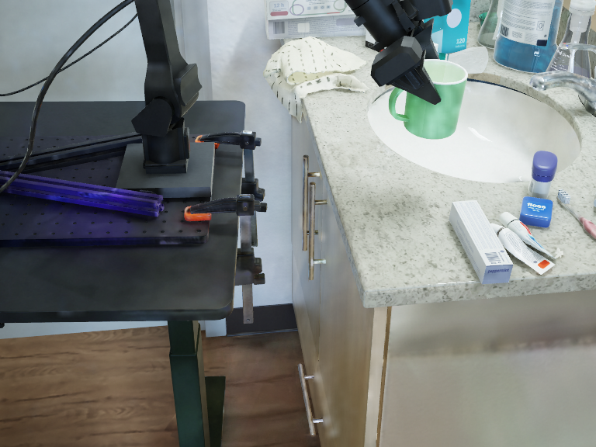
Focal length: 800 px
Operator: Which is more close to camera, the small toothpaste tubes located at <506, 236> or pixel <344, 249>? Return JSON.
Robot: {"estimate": "small toothpaste tubes located at <506, 236>"}
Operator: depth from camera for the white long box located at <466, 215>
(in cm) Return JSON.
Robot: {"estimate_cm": 105.3}
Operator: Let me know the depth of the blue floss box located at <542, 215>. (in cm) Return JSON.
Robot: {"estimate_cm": 107.8}
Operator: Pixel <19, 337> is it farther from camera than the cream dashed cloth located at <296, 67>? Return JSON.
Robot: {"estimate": true}
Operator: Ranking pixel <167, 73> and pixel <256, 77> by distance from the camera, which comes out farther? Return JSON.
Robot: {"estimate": "pixel <256, 77>"}
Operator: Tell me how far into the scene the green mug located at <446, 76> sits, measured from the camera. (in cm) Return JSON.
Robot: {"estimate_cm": 107.9}
